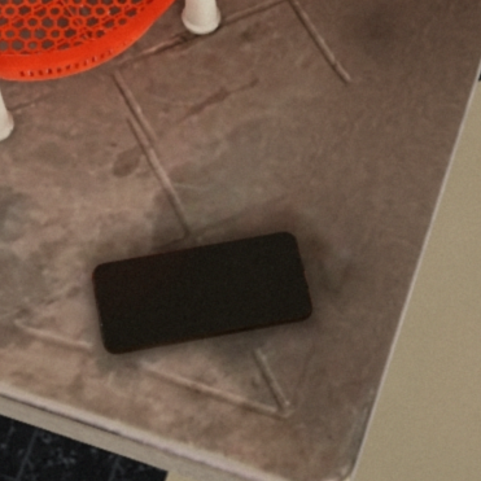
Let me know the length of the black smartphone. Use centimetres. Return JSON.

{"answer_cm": 16}

